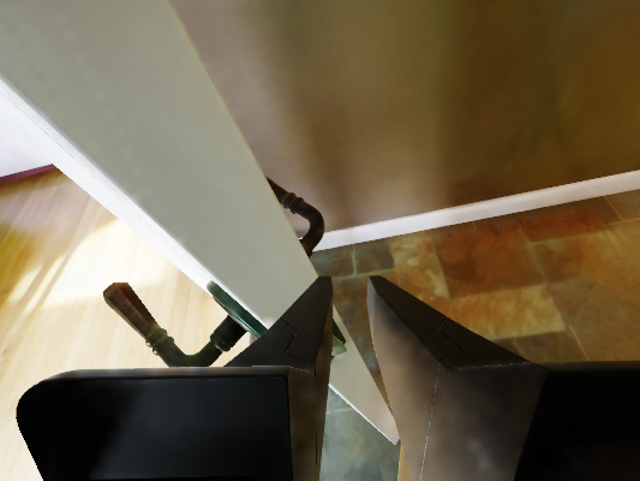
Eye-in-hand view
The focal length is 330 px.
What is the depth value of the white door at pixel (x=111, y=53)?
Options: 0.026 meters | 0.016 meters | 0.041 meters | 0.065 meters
0.065 meters
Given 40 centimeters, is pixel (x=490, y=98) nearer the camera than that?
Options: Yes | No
No
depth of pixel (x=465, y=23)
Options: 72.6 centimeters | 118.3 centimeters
72.6 centimeters
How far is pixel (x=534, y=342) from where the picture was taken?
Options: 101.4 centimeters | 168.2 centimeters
101.4 centimeters
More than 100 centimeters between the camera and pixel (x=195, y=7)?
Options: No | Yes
No
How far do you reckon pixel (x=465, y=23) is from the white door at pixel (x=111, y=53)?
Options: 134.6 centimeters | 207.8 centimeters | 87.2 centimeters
87.2 centimeters
